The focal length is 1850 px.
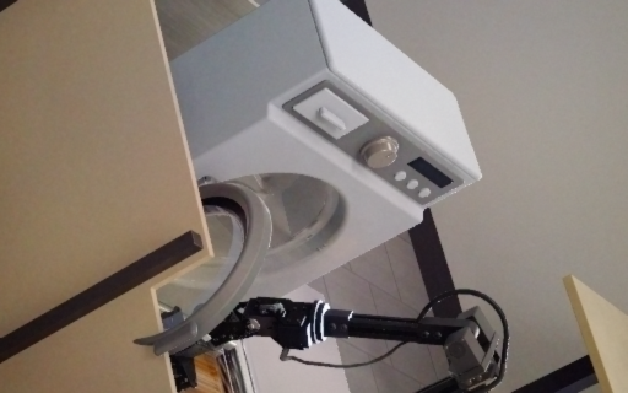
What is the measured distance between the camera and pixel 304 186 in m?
2.495

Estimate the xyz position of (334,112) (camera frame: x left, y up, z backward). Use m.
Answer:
(-0.024, 0.101, -2.224)

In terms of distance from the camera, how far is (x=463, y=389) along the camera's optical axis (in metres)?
2.121

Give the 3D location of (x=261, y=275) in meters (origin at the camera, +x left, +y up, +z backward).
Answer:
(0.071, -0.107, -2.502)

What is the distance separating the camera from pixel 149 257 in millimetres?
2125

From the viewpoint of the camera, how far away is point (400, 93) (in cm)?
231.6

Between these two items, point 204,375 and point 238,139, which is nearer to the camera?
point 238,139

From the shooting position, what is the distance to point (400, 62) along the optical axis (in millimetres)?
2380

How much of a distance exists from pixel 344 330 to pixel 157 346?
21.7 cm

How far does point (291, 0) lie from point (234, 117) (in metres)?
0.157

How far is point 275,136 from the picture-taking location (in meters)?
2.220

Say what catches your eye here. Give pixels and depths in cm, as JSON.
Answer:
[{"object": "washing machine soap drawer", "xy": [324, 112], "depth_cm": 220.4}, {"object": "washing machine dial", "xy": [372, 149], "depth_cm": 229.8}]

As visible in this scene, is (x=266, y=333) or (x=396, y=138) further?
(x=396, y=138)

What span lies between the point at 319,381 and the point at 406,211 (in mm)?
760

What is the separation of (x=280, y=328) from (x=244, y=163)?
23.5cm

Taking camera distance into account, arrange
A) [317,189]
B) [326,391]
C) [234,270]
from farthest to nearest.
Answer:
[326,391] > [317,189] > [234,270]

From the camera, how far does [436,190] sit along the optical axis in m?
2.440

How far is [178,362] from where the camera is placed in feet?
7.302
